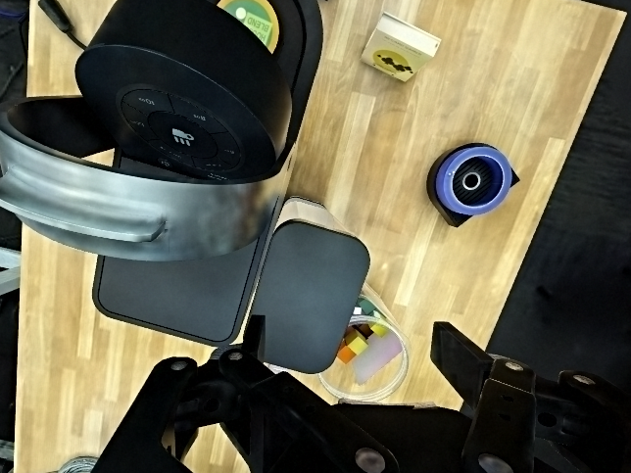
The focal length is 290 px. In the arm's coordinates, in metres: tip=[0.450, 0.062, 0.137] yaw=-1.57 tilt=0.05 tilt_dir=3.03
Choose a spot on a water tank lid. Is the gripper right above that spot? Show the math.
Water tank lid: at (304, 295)
Where the gripper would land: (330, 286)
Offset right in the picture ~ -0.020 m
Offset up in the picture ~ -0.007 m
Picture right, in the arm's axes = (cos(yaw), sin(yaw)) = (cos(-1.57), sin(-1.57)) = (0.001, -1.000)
Picture up, in the arm's axes = (-sin(yaw), cos(yaw)) = (1.000, 0.001)
Move = offset right * picture right + offset up * picture up = -0.020 * (0.001, -1.000) + (-0.007) * (1.000, 0.001) = (-0.007, 0.020) m
New position = tip + move = (0.450, 0.062) + (-0.007, 0.020) = (0.443, 0.082) m
Distance to move = sqrt((-0.007)**2 + 0.020**2) = 0.021 m
Lined up (within 0.02 m)? 0.021 >= 0.02, so no
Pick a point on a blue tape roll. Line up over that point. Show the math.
Blue tape roll: at (445, 178)
Where the gripper would land: (330, 286)
Offset right in the picture ~ 0.201 m
Offset up in the picture ~ 0.086 m
Picture right, in the arm's axes = (cos(yaw), sin(yaw)) = (cos(-1.57), sin(-1.57)) = (0.001, -1.000)
Picture up, in the arm's axes = (-sin(yaw), cos(yaw)) = (1.000, 0.001)
Move = offset right * picture right + offset up * picture up = 0.201 * (0.001, -1.000) + 0.086 * (1.000, 0.001) = (0.086, -0.201) m
New position = tip + move = (0.450, 0.062) + (0.086, -0.201) = (0.536, -0.139) m
Distance to move = sqrt(0.086**2 + (-0.201)**2) = 0.219 m
Lined up before the move (within 0.02 m)? 0.219 >= 0.02, so no
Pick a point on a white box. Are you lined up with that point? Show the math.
White box: at (397, 45)
Where the gripper would land: (330, 286)
Offset right in the picture ~ 0.101 m
Offset up in the picture ~ 0.256 m
Picture right, in the arm's axes = (cos(yaw), sin(yaw)) = (cos(-1.57), sin(-1.57)) = (0.001, -1.000)
Picture up, in the arm's axes = (-sin(yaw), cos(yaw)) = (1.000, 0.001)
Move = offset right * picture right + offset up * picture up = 0.101 * (0.001, -1.000) + 0.256 * (1.000, 0.001) = (0.256, -0.101) m
New position = tip + move = (0.450, 0.062) + (0.256, -0.101) = (0.706, -0.039) m
Distance to move = sqrt(0.256**2 + (-0.101)**2) = 0.275 m
Lined up (within 0.02 m)? 0.275 >= 0.02, so no
